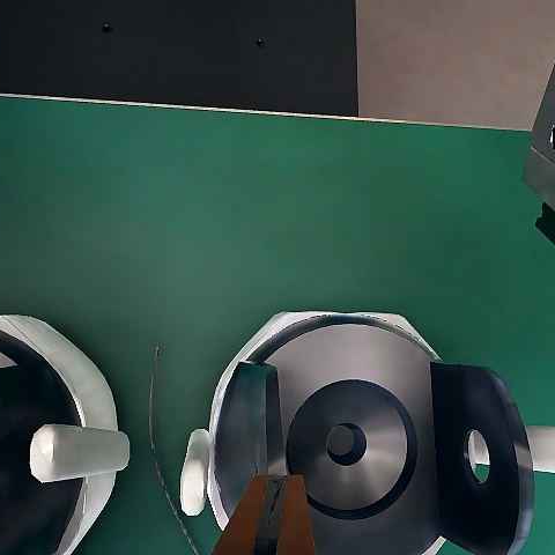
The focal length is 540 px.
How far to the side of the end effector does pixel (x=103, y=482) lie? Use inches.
3 in to the left
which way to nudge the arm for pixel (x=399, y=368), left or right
Right
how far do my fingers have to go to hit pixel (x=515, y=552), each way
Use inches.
3 in to the right / 1 in down / 1 in forward
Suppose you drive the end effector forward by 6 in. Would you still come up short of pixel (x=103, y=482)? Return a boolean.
False
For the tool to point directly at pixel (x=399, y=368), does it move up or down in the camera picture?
Up
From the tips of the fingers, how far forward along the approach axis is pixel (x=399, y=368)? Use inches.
3 in
